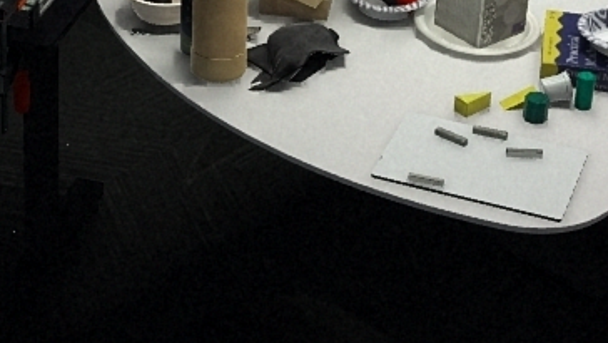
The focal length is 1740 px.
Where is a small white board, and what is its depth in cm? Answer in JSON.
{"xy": [493, 188], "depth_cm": 261.8}
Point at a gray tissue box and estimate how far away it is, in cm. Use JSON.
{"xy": [488, 9], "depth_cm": 296.8}
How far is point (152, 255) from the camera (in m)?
3.673
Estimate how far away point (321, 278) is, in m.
3.626
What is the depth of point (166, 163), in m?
3.983
